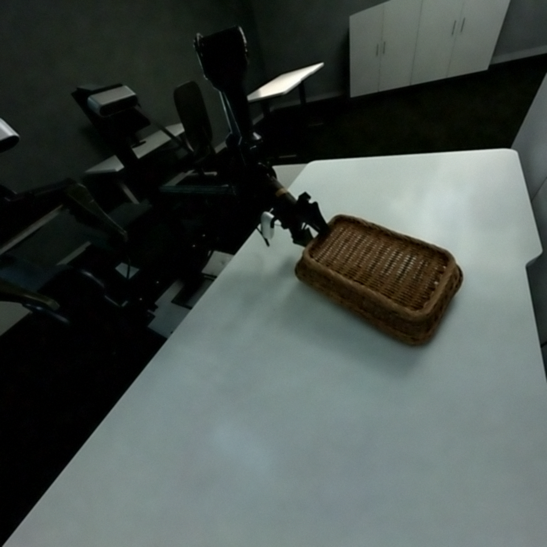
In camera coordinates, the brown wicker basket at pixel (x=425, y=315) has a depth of 35 centimeters.
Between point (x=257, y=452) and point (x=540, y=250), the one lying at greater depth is point (x=540, y=250).
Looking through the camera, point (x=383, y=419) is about 33 centimeters away.
